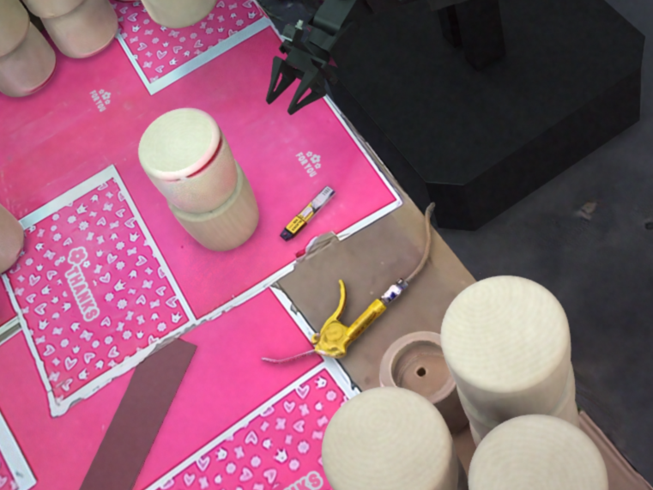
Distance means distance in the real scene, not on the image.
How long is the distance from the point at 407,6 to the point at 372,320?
3.684ft

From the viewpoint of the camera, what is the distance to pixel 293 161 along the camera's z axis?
1977mm

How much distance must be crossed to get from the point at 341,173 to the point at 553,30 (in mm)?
833

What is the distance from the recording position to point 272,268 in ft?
6.161

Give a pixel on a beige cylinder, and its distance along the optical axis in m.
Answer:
[99,22], 2.173 m

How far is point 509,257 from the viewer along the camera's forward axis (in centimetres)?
251.7

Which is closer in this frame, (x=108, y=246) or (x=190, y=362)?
(x=190, y=362)

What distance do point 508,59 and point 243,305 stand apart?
3.274 ft

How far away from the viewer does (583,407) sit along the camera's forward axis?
2.305 m

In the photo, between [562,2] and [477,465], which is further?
[562,2]

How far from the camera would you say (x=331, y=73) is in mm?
1848

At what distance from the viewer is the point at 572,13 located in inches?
98.47

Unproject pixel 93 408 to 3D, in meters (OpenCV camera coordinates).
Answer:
(-0.399, 0.278, 1.829)

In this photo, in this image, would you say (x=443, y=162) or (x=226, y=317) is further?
(x=443, y=162)

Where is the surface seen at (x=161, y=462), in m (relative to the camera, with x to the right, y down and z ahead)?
(-0.269, 0.356, 1.750)

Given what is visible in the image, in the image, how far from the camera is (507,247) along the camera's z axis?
253.0cm

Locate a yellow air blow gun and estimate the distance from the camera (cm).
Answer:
(336, 331), 176.4 cm

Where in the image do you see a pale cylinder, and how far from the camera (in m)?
[195,172], 1.695 m

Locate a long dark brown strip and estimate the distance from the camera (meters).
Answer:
[155,378], 1.825 meters

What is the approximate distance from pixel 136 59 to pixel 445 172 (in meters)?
0.712

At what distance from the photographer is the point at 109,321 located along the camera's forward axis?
6.249 ft
